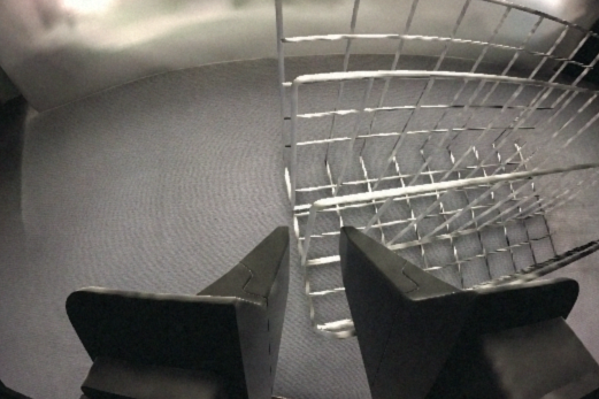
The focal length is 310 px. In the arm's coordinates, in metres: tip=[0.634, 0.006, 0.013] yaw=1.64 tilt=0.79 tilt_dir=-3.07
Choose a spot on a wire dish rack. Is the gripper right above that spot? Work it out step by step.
Wire dish rack: at (547, 265)
Where the gripper would land: (301, 278)
Error right in the picture ≈ 0.144 m
Error up in the picture ≈ -0.011 m, ignoring height (the point only appears above the landing spot because of the viewpoint)
Picture right, in the arm's axes = (cos(yaw), sin(yaw)) = (cos(1.64), sin(1.64)) = (-0.069, 0.998)
Picture up, in the arm's axes = (-sin(yaw), cos(yaw)) = (-0.998, -0.069)
Move = error right × picture right + error up × picture up = 0.144 × (-0.069, 0.998) + (-0.011) × (-0.998, -0.069) = (0.001, 0.144) m
Goal = tip + move = (0.634, 0.006) + (0.001, 0.144) = (0.635, 0.150) m
Length of the move = √(0.001² + 0.144²) = 0.144 m
Lined up (within 0.02 m)? 0.144 ≥ 0.02, so no
